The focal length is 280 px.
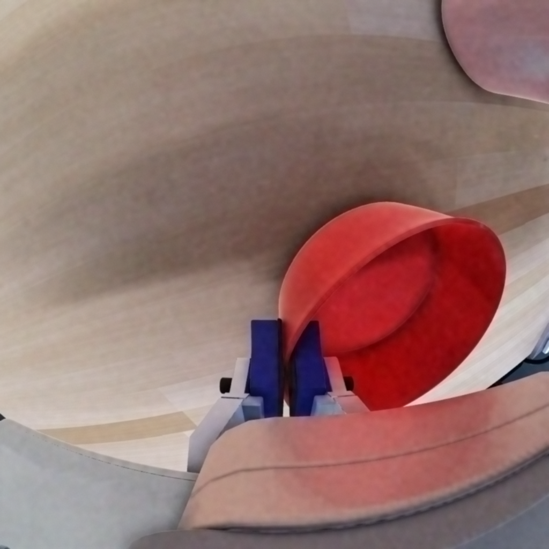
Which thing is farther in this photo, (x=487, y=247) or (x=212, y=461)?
(x=487, y=247)

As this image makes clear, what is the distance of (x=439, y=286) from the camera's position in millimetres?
146

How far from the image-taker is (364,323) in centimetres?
15.5

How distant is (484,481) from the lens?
1.8 centimetres

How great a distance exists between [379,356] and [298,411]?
0.313 feet

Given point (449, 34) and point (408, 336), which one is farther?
point (408, 336)

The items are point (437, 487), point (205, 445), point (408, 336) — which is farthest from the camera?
point (408, 336)

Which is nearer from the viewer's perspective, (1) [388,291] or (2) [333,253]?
(2) [333,253]

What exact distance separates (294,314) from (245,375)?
0.03m

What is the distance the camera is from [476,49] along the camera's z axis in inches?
2.91

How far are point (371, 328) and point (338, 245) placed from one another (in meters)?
0.09

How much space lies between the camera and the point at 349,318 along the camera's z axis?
150mm

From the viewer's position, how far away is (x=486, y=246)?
0.309ft

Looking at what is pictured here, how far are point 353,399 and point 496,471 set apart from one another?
0.199 ft

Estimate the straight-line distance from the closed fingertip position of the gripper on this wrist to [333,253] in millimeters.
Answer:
42

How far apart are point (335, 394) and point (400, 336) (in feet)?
0.34

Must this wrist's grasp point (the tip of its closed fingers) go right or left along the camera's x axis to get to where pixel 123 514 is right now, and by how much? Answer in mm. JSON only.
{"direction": "left", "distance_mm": 37}

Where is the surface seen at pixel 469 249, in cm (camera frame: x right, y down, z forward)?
(9.4, -1.2, 10.9)

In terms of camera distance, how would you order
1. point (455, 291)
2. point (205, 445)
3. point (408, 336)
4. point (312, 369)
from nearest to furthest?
point (205, 445) → point (312, 369) → point (455, 291) → point (408, 336)

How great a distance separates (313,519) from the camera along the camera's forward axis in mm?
18

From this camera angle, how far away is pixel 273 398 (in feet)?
0.27

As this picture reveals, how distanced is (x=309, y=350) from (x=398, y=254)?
0.08m

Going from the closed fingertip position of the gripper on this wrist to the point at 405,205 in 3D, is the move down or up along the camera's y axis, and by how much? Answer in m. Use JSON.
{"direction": "up", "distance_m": 0.054}

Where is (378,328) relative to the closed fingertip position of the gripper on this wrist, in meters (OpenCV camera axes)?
(0.061, 0.009, 0.048)

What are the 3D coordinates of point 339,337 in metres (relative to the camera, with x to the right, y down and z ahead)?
(0.038, 0.037, 0.157)

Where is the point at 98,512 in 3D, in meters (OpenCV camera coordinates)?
(-0.039, 0.053, 0.036)

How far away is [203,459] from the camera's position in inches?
2.34
